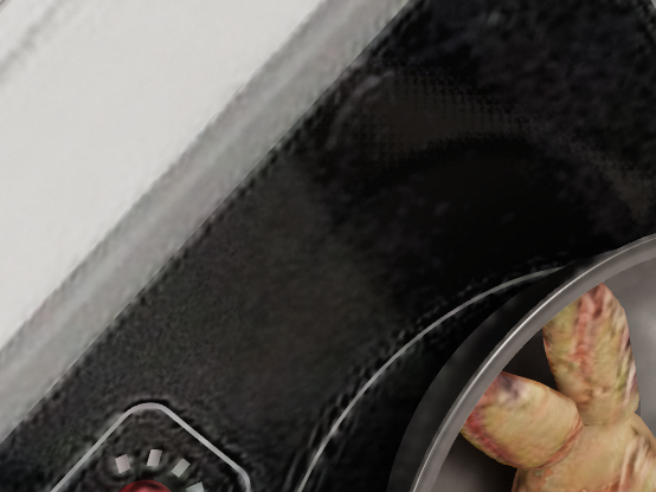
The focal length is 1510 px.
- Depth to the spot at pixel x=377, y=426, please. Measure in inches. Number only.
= 9.7
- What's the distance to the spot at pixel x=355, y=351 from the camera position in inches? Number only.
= 9.4
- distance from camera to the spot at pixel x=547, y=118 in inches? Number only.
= 9.6
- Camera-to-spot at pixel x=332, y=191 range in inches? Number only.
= 8.9
